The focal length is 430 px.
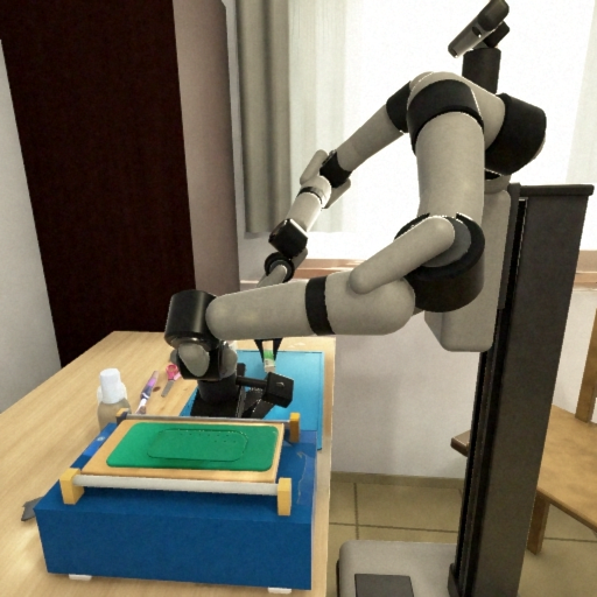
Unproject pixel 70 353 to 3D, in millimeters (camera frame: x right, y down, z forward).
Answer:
(-640, 156, 1198)

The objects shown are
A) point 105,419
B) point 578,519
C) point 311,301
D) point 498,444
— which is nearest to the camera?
point 311,301

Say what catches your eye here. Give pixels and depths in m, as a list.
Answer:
- blue screen separator machine (219, 511): 0.414 m

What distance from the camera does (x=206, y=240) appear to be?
3.902 feet

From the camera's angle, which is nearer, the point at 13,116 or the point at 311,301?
the point at 311,301

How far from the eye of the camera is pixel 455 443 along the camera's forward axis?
47.26 inches

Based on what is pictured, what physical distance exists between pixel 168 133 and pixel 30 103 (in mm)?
339

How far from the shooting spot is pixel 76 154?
1037mm

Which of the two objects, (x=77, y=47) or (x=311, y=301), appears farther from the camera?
(x=77, y=47)

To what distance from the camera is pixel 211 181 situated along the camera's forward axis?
1.221 meters

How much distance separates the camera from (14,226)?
1032mm

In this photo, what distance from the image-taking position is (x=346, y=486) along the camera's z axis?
1760 mm

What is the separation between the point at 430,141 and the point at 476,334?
39.1 centimetres

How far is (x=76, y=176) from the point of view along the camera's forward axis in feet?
3.452

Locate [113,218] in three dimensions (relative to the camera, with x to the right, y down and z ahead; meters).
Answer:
(-0.465, -0.201, 1.074)

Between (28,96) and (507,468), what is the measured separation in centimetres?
135.1

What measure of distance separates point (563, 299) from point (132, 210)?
0.962m

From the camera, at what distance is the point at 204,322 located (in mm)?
481
